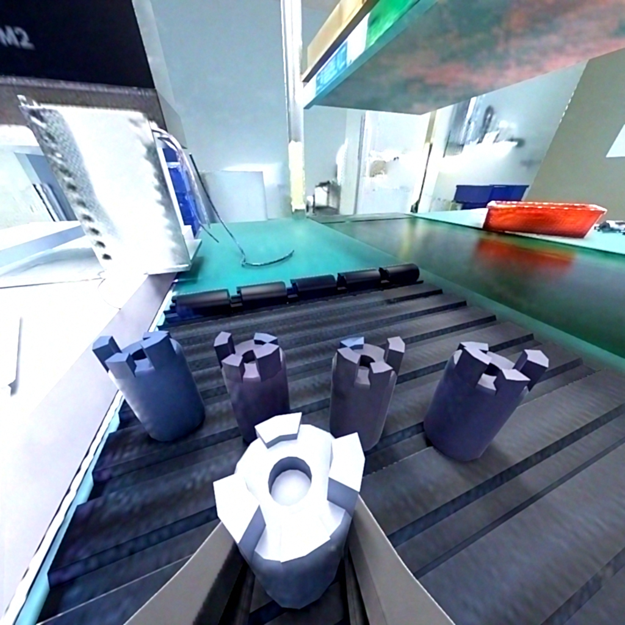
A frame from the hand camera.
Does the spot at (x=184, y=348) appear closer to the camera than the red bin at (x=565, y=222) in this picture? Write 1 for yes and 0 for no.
1
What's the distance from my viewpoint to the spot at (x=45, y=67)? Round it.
20 cm
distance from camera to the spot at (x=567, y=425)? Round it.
13 cm
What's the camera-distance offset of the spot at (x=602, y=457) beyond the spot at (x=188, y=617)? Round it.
8 cm
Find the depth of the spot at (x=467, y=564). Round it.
8 cm
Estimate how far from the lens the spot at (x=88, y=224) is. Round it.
26 cm
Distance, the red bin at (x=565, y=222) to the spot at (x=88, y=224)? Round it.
98 cm
